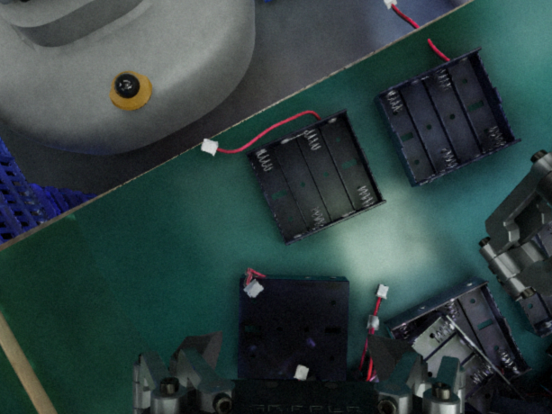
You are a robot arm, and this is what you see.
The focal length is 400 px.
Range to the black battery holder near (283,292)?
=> 22.8 centimetres
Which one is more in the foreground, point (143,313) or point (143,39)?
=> Point (143,313)
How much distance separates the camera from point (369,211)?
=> 24.3 centimetres
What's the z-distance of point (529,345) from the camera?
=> 24.1 centimetres
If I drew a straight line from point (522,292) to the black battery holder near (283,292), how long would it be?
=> 11.9 centimetres
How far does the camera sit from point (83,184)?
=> 98.1 centimetres
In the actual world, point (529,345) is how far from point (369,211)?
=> 12.7 centimetres
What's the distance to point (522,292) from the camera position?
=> 15.6 centimetres
